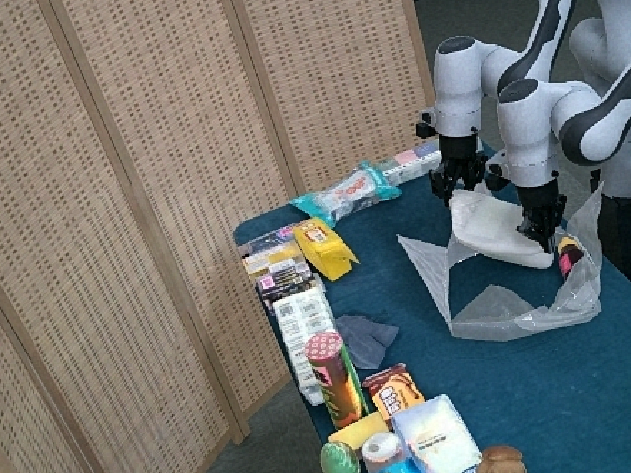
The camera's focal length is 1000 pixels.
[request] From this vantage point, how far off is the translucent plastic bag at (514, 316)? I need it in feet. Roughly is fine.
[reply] Around 6 feet.
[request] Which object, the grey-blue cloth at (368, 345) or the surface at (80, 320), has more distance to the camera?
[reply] The surface at (80, 320).
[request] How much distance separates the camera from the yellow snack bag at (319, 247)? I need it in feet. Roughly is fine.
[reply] Around 7 feet.
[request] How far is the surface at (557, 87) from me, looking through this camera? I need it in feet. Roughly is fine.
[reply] Around 6 feet.
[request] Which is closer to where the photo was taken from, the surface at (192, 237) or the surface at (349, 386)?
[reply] The surface at (349, 386).
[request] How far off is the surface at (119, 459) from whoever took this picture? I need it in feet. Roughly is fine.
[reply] Around 9 feet.
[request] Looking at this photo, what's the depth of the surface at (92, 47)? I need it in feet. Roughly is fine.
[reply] Around 8 feet.
